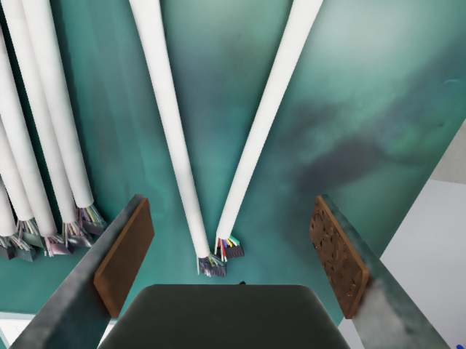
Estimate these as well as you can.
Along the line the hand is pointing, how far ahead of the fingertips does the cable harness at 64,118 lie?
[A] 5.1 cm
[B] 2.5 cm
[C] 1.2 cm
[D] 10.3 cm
[A] 5.1 cm
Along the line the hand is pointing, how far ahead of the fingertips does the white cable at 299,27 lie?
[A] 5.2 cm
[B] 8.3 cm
[A] 5.2 cm
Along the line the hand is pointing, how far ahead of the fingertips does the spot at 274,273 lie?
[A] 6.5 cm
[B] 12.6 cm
[A] 6.5 cm
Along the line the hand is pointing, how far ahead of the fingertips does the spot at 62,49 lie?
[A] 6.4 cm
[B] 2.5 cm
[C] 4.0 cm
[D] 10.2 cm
[A] 6.4 cm
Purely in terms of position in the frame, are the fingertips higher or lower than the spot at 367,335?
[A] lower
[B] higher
[B] higher
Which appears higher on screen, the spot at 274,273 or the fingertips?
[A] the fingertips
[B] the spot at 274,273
[A] the fingertips
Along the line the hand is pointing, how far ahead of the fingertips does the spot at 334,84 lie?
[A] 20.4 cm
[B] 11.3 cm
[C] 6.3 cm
[C] 6.3 cm
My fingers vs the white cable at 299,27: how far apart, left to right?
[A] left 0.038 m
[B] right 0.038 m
[B] right 0.038 m
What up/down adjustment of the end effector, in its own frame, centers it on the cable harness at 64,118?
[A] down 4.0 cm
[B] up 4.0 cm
[B] up 4.0 cm
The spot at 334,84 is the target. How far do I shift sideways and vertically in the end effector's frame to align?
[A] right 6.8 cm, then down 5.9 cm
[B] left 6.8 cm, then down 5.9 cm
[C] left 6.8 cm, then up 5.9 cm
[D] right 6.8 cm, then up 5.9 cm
[D] right 6.8 cm, then up 5.9 cm
